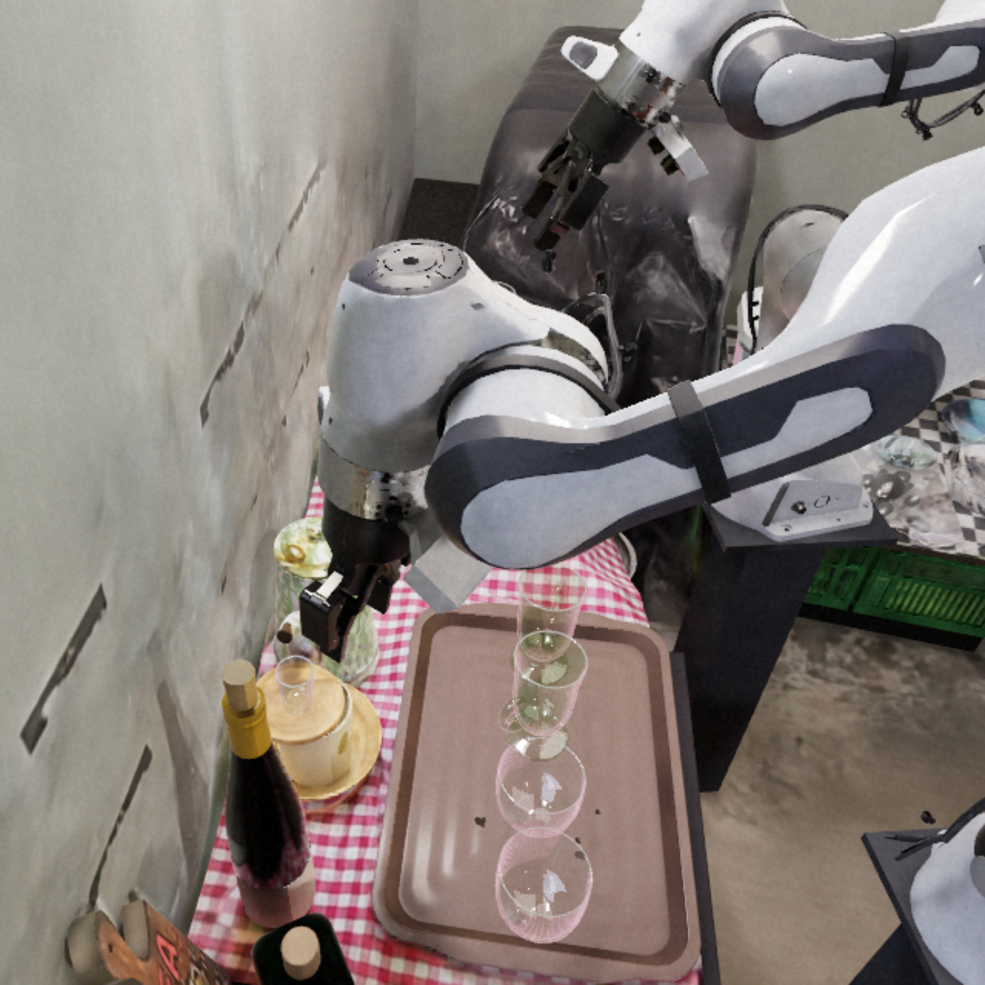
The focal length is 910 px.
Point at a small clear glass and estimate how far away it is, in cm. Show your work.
Location: (294, 682)
Edge pixels: (294, 655), (294, 715)
Size in the image = 715 - 655 = 60 px
Real size ≈ 6.1 cm
Depth = focal length × real size / size in the image = 910 × 6.1 / 60 = 92.5 cm
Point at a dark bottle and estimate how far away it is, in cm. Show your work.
Location: (273, 887)
Edge pixels: (224, 815), (301, 800)
Size in the image = √((301 - 224)² + (815 - 800)²) = 78 px
Real size ≈ 6.6 cm
Depth = focal length × real size / size in the image = 910 × 6.6 / 78 = 77.0 cm
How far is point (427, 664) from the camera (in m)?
1.095
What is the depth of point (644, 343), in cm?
163.4
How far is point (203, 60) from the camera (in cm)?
71.7
